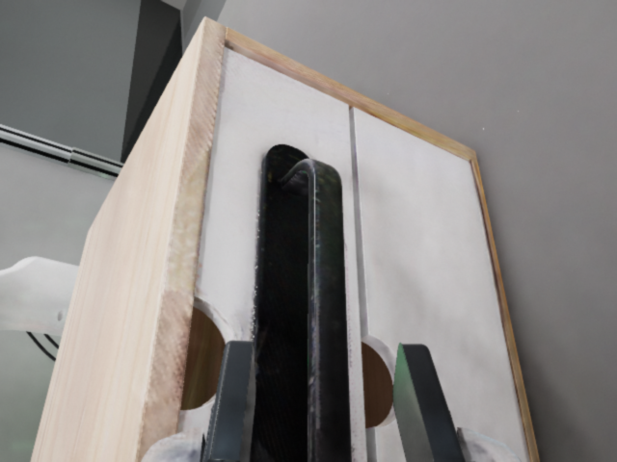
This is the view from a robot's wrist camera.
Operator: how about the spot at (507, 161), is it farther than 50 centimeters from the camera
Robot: no
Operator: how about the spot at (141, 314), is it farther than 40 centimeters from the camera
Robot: no
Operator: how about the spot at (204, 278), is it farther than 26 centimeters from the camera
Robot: no
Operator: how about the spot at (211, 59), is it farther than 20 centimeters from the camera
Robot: yes
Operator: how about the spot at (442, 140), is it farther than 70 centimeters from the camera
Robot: no
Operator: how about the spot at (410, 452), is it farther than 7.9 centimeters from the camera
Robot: yes
